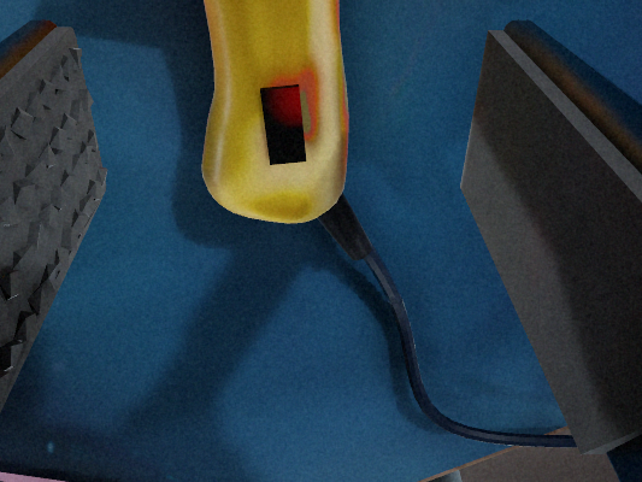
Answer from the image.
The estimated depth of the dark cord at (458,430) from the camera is 18.4 centimeters.
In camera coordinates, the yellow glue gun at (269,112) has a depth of 11.1 centimeters.
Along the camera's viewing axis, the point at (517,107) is 7.1 centimeters out.
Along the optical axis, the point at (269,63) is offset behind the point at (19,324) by 4.5 centimeters.
